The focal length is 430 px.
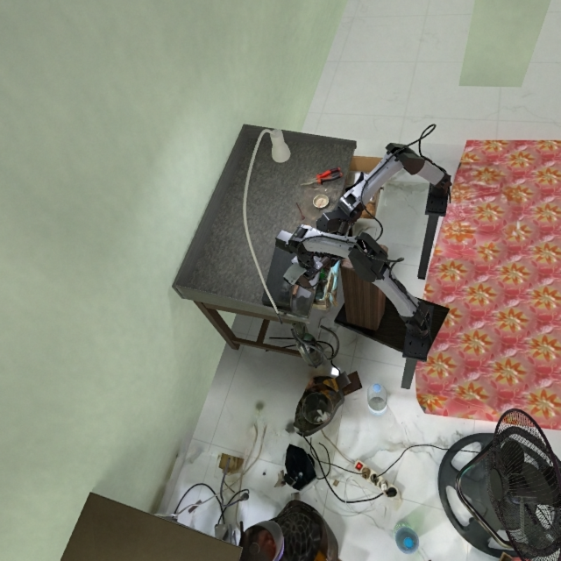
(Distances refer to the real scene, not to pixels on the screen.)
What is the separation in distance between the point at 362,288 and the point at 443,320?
57.8cm

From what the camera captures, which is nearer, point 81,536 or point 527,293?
point 81,536

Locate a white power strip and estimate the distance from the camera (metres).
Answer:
(380, 483), 1.860 metres

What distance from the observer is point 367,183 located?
1430 mm

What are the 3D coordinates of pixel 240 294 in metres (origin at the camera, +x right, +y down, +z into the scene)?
(-0.161, 0.055, 1.723)

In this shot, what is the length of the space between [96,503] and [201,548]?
0.399m

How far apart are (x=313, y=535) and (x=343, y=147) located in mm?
1696

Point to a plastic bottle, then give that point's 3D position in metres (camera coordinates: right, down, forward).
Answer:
(401, 529), at (0.455, 0.941, 1.606)

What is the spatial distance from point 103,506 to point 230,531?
69.0 centimetres

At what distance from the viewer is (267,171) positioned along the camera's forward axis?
202.7 cm

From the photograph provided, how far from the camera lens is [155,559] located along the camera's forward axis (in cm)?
131.4

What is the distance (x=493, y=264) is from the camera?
2304 millimetres

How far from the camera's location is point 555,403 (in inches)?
75.61

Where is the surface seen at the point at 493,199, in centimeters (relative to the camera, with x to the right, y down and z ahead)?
(125.1, -47.7, 250.4)

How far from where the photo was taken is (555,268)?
7.309 ft

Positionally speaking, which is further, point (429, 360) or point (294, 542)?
point (429, 360)

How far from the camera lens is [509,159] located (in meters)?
2.619

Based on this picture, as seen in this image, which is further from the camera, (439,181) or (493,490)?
(439,181)

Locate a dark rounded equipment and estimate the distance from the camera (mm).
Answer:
(317, 390), 2056 mm

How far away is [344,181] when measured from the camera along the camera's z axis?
1.910m

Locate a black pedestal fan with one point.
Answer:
(503, 486)

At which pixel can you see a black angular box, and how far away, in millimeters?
(301, 470), 1942 millimeters
